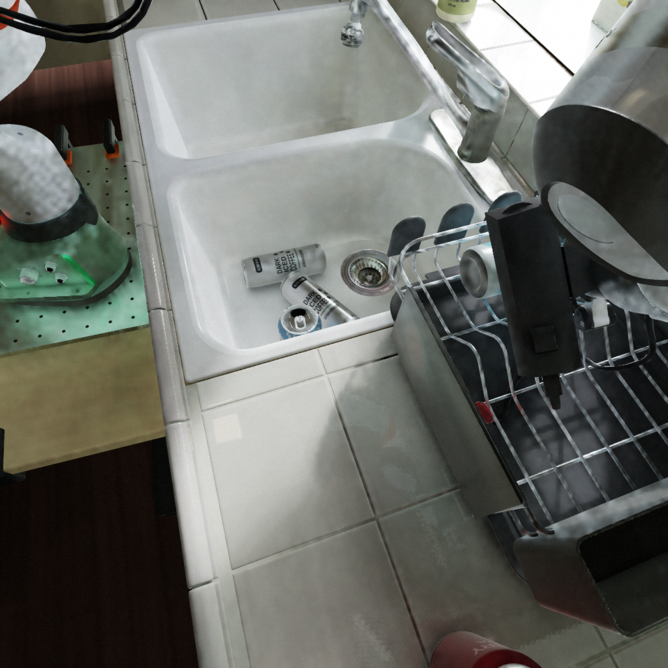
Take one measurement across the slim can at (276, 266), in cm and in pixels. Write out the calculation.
Physical span ≈ 15.4 cm
Endpoints: (243, 274), (325, 256)
Apparent span = √((325 − 243)² + (274 − 256)²) = 84 px
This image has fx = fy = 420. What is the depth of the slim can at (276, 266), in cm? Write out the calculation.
Distance from the camera = focal length × physical span ÷ apparent span = 420 × 15.4 ÷ 84 = 77.0 cm
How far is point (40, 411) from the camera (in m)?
0.66
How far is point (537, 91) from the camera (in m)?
0.65
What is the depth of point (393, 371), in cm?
50.2
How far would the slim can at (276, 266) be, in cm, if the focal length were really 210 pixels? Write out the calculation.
Distance from the camera = focal length × physical span ÷ apparent span = 210 × 15.4 ÷ 84 = 38.5 cm
